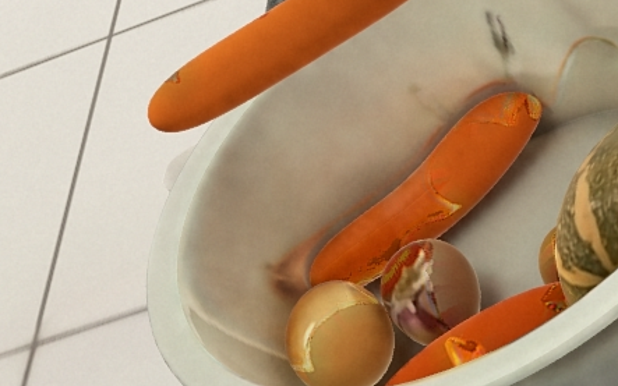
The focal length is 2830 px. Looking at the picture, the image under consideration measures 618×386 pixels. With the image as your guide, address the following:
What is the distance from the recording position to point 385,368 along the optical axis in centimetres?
107.9

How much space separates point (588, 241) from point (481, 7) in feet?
0.565

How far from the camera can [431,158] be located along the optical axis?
112.7 cm

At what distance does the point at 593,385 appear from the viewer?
0.948m

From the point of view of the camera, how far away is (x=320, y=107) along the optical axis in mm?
1120

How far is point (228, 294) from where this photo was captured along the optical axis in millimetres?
1076

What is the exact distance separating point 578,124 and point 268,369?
0.554ft

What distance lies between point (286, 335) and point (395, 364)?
0.148ft

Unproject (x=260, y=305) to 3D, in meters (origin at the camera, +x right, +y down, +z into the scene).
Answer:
(-0.019, 0.044, 1.092)

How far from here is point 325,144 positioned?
3.689ft

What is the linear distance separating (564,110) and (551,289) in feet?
0.428

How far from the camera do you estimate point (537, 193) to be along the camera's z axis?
1.121m

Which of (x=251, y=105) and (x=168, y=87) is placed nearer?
(x=168, y=87)

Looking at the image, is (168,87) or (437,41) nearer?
(168,87)

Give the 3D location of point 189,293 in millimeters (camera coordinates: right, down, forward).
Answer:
(-44, 37, 1048)

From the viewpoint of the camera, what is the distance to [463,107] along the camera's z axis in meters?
1.139

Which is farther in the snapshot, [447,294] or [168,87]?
[447,294]
